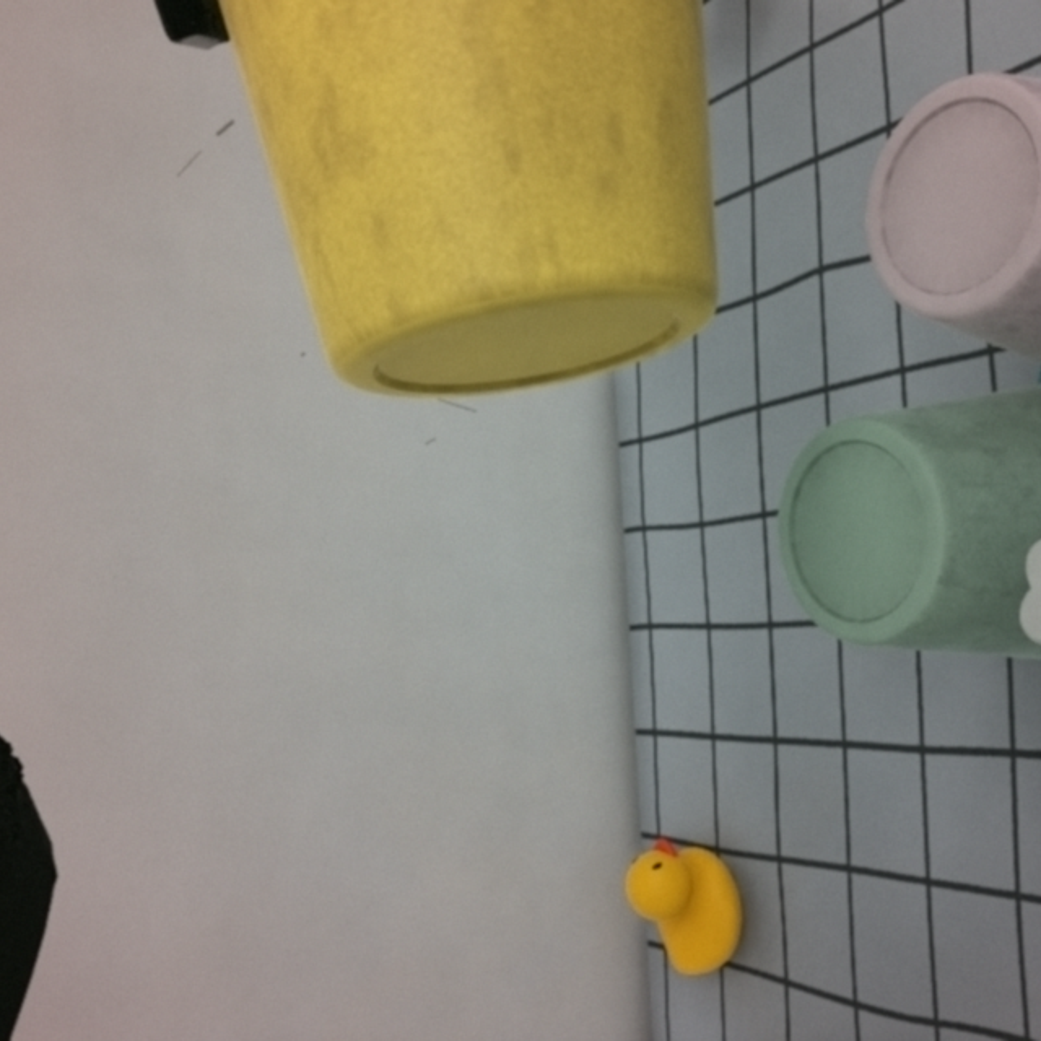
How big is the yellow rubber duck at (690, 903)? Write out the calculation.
Physical size ~ 5.3 cm
Edge pixels: (653, 849), (728, 958)
Apparent size = sqrt((728 - 653)**2 + (958 - 849)**2) = 132 px
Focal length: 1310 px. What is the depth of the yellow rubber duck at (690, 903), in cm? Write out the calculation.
Depth = focal length * physical size / apparent size = 1310 * 5.3 / 132 = 52.6 cm
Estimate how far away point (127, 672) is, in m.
0.487
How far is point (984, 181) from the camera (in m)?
0.288
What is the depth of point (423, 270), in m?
0.158
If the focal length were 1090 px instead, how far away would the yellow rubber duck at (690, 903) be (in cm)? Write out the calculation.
Depth = focal length * physical size / apparent size = 1090 * 5.3 / 132 = 43.8 cm
